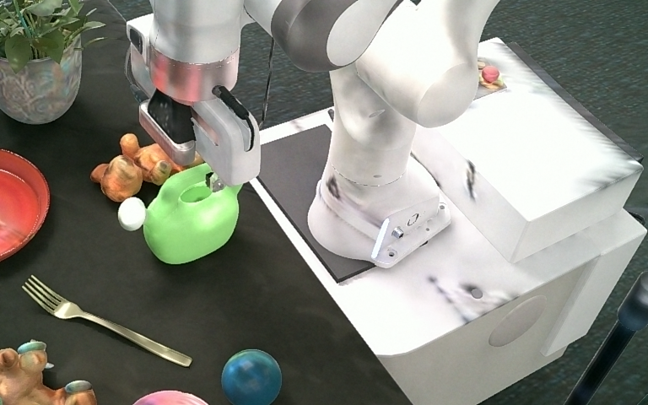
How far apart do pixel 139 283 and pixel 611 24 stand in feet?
6.59

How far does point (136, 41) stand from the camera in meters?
0.88

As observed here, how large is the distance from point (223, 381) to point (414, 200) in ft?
1.51

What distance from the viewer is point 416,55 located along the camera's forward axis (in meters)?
0.98

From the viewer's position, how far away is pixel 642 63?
2463 mm

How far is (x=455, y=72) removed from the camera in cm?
97.3

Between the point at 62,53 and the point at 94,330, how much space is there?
0.34 metres

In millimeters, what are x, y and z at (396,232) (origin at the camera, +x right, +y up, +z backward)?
(105, -43, -1246)

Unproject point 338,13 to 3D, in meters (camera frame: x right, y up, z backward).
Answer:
(0.013, 0.166, -0.759)

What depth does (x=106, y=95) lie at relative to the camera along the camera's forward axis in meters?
1.23

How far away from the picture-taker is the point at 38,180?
107.8 centimetres

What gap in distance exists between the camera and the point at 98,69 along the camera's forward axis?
126.4cm

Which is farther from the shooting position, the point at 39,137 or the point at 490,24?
the point at 490,24

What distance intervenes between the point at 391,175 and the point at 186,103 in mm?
382

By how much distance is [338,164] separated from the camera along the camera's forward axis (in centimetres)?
116.6

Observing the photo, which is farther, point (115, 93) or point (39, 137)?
point (115, 93)

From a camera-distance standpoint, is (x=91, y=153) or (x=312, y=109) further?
(x=312, y=109)
